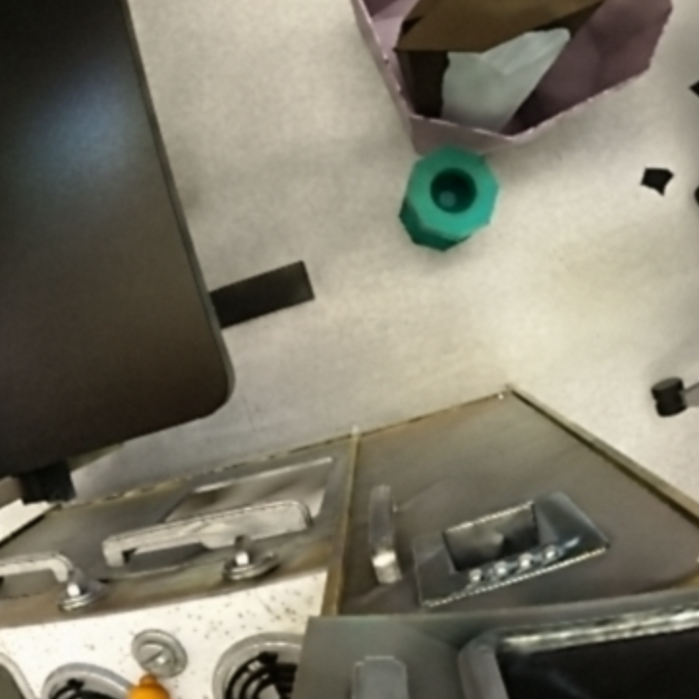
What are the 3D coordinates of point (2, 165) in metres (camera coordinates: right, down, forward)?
(-0.214, -0.112, 0.319)

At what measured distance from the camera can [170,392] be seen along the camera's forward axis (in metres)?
0.325

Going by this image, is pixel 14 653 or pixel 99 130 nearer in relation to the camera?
pixel 99 130

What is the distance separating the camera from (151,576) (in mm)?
579

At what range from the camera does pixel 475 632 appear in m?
0.257

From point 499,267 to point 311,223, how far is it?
328 millimetres

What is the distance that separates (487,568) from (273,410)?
684 mm

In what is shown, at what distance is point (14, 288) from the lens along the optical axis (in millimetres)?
325

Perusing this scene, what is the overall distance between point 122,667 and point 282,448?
1.894 feet

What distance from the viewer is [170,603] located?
19.17 inches

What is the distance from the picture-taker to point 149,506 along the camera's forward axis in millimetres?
908

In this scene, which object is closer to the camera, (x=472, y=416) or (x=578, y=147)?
(x=472, y=416)

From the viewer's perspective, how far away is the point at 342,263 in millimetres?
1016

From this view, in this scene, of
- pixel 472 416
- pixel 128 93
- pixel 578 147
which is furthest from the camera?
pixel 578 147

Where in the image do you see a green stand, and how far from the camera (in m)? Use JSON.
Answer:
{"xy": [443, 194], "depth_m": 0.866}

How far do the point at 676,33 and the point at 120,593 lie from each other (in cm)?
128.5

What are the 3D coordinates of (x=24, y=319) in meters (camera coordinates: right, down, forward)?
(-0.194, -0.018, 0.326)

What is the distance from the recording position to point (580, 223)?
0.990 metres
